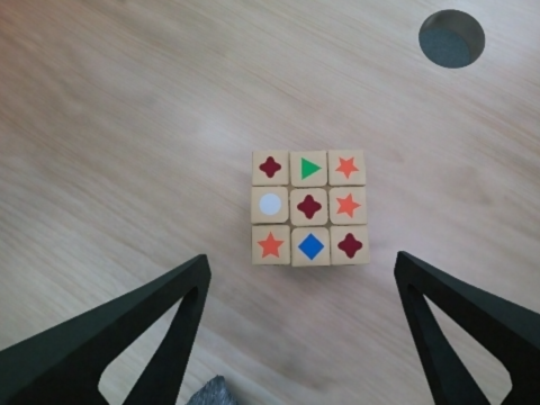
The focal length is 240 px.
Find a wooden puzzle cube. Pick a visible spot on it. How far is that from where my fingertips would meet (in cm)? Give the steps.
Where the fingertips would meet: pixel (301, 263), depth ≈ 11.5 cm
Wooden puzzle cube: pixel (303, 201), depth ≈ 11.6 cm
Ahead = object depth - fingertip depth = 11.6 - 11.5 = 0.1 cm
Right of the fingertips ≈ 0.1 cm
Down from the fingertips ≈ -2.9 cm
Straight-line distance = √(ahead² + right² + down²) = √(0.1² + 0.1² + (-2.9)²) = 2.9 cm
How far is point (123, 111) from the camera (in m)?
0.189
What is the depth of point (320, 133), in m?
0.181
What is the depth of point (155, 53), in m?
0.194
